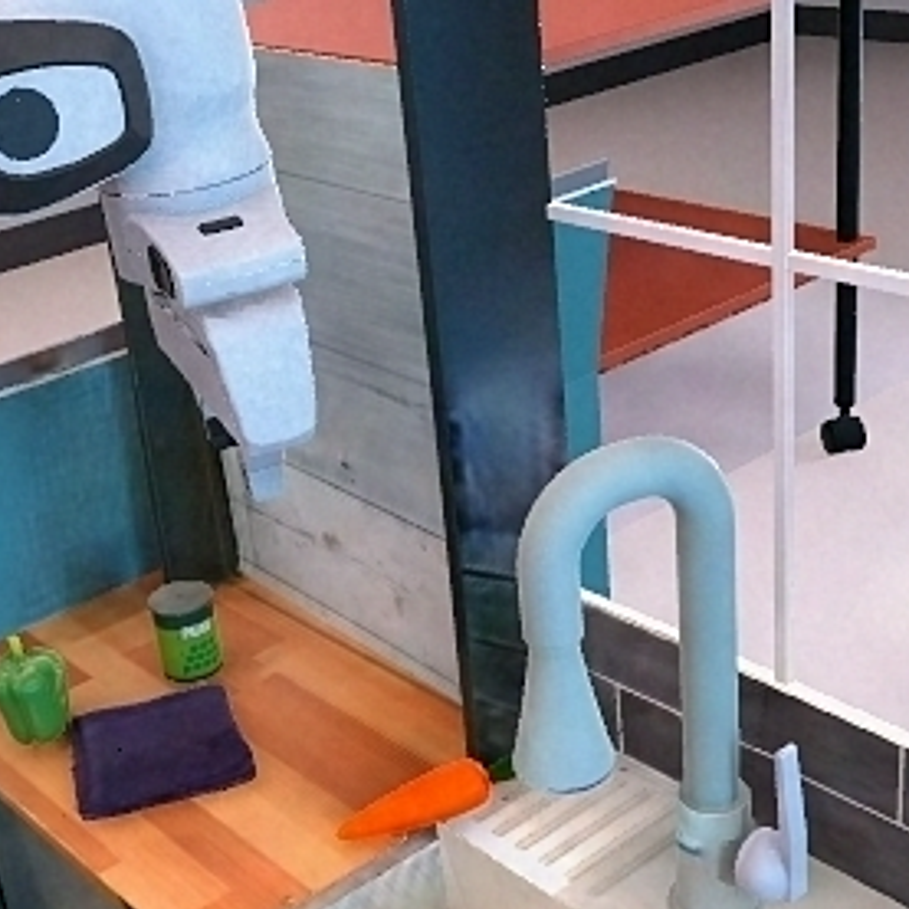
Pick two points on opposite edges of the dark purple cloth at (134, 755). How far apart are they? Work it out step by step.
Physical size: about 10.5 cm
Edges: (72, 770), (242, 732)
Size in the image = sqrt((242 - 72)^2 + (770 - 732)^2) = 174 px
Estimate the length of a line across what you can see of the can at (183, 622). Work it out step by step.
Physical size: about 6.8 cm
Edges: (177, 581), (193, 681)
Size in the image = sqrt((193 - 177)^2 + (681 - 581)^2) = 101 px
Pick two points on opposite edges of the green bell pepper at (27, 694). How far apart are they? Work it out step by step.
Physical size: about 6.0 cm
Edges: (27, 649), (27, 744)
Size in the image = 744 - 649 = 95 px
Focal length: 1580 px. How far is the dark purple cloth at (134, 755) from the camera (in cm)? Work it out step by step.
Depth = focal length * physical size / size in the image = 1580 * 10.5 / 174 = 95.3 cm
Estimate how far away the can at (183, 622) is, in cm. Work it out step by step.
Depth = focal length * physical size / size in the image = 1580 * 6.8 / 101 = 106.4 cm
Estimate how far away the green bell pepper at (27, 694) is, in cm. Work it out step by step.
Depth = focal length * physical size / size in the image = 1580 * 6.0 / 95 = 99.8 cm
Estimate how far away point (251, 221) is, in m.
0.76
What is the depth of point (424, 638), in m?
1.01
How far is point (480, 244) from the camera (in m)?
0.80
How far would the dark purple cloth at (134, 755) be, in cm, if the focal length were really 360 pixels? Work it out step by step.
Depth = focal length * physical size / size in the image = 360 * 10.5 / 174 = 21.7 cm
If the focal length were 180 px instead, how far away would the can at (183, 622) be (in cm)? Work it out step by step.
Depth = focal length * physical size / size in the image = 180 * 6.8 / 101 = 12.1 cm
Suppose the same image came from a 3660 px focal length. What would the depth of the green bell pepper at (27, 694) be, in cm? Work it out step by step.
Depth = focal length * physical size / size in the image = 3660 * 6.0 / 95 = 231.2 cm
